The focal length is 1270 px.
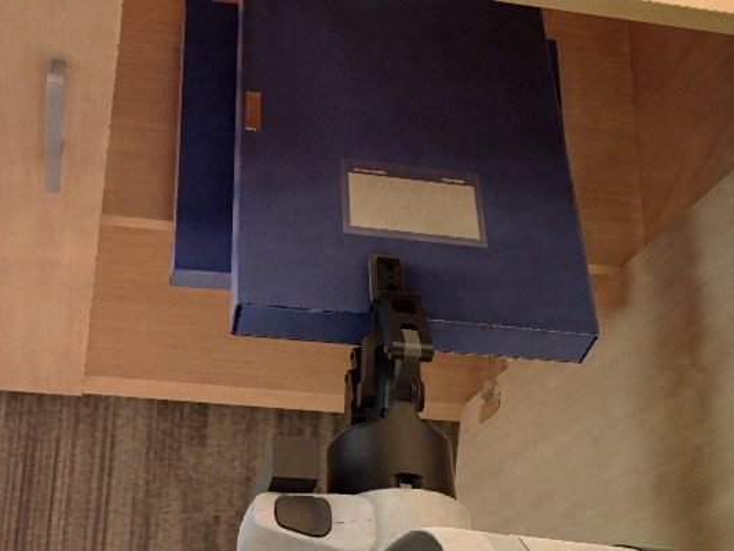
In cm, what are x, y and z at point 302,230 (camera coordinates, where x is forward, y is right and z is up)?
(81.7, -4.2, 2.9)

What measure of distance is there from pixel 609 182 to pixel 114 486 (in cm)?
64.1

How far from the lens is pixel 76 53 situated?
27.77 inches

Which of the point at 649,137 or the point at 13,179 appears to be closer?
the point at 13,179

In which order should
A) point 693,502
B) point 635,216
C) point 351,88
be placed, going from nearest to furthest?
1. point 693,502
2. point 351,88
3. point 635,216

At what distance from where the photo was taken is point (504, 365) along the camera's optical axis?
4.406 ft

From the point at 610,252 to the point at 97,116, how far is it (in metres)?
0.47

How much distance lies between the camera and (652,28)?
1.10m

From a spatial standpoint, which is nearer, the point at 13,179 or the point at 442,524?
the point at 442,524

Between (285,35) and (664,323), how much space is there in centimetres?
34.8

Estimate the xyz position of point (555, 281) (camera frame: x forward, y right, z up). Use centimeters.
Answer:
(83.9, 12.4, -0.4)

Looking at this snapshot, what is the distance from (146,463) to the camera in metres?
1.40

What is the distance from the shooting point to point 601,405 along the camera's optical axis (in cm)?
102.8

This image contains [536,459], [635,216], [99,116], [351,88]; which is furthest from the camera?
[536,459]

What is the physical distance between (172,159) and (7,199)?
0.16 m

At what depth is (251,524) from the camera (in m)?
0.68

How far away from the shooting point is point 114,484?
1378mm

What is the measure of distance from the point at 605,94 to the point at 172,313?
53.7 cm

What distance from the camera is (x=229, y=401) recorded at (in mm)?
1429

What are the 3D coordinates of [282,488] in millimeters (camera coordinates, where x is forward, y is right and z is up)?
(690, -46, -116)

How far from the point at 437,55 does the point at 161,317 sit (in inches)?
21.96

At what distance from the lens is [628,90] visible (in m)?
1.13

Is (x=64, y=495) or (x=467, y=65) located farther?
(x=64, y=495)
